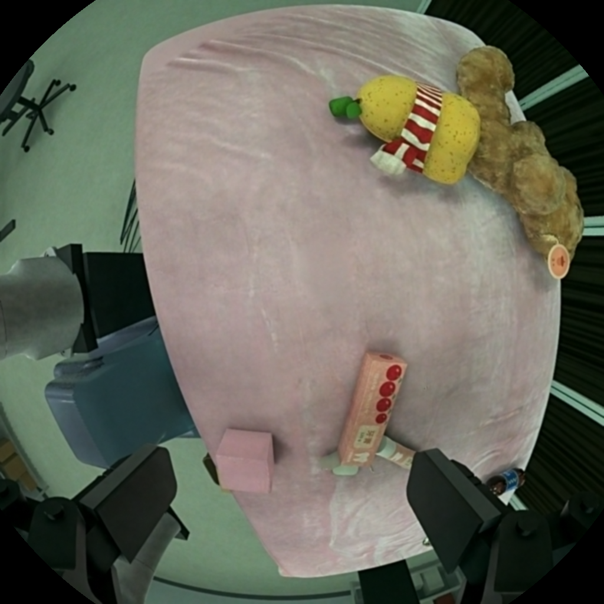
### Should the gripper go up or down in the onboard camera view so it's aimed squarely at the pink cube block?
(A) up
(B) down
B

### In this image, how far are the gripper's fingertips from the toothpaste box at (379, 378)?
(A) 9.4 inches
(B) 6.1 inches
A

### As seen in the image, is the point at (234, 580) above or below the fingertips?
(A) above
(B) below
B

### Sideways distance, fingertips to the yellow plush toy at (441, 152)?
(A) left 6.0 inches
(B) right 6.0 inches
B

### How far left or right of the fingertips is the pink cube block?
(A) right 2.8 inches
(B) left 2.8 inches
B

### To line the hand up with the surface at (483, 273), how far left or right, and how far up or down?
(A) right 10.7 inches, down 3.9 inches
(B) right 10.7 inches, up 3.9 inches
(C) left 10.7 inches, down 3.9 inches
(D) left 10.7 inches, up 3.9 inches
B

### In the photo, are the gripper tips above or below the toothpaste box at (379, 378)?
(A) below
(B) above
A

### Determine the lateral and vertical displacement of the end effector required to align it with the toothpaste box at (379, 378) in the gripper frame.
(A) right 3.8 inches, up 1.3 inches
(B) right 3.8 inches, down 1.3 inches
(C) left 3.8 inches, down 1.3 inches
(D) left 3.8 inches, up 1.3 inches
B

